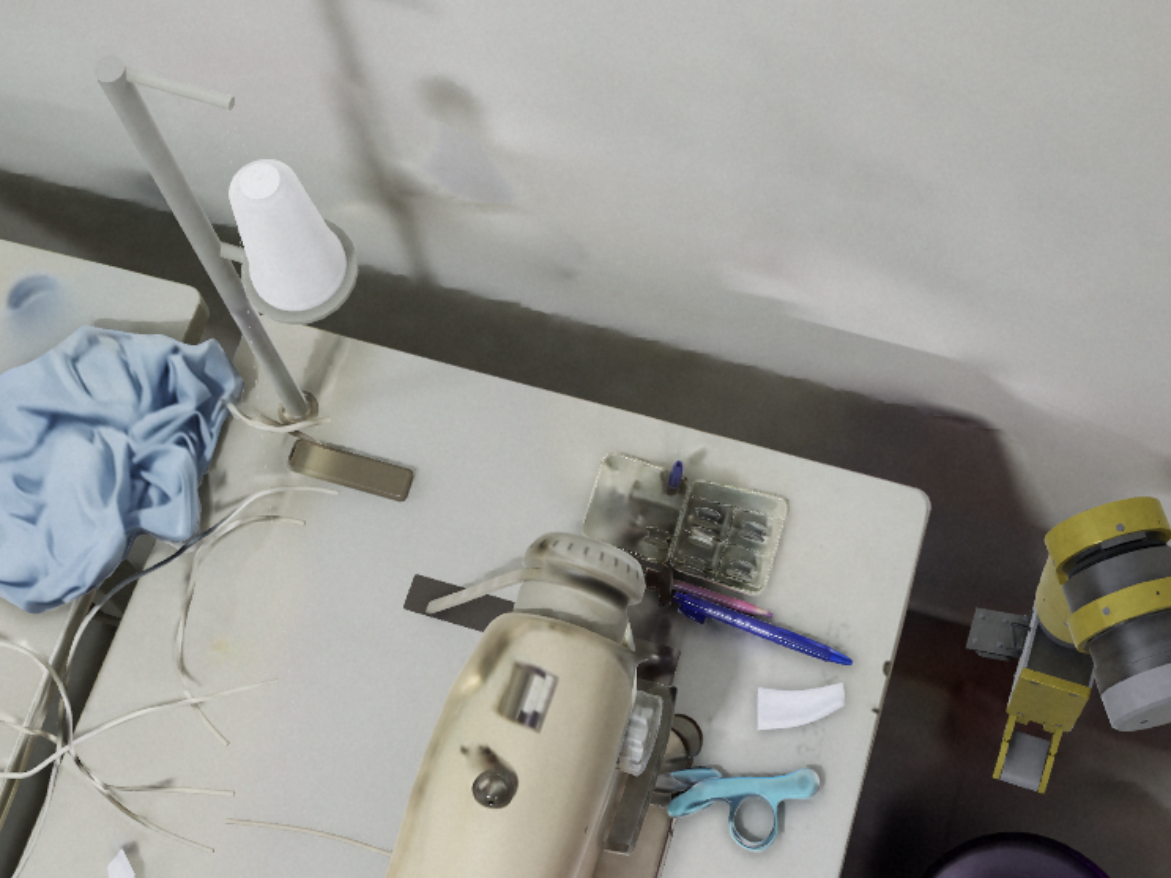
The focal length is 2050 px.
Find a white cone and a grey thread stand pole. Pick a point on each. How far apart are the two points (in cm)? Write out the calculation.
White cone: pixel (279, 207), depth ≈ 122.0 cm
Grey thread stand pole: pixel (208, 248), depth ≈ 132.4 cm
Difference across the image ≈ 6.7 cm
Depth difference = 132.4 − 122.0 = 10.4 cm
Straight-line distance = √(difference across the image² + depth difference²) = √(6.7² + 10.4²) = 12.4 cm
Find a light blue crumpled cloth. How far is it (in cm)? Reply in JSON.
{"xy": [66, 434], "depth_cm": 157.3}
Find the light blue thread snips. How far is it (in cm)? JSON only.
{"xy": [667, 784], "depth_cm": 146.4}
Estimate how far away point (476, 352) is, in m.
1.99
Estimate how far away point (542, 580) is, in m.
1.34
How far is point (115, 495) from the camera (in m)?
1.54
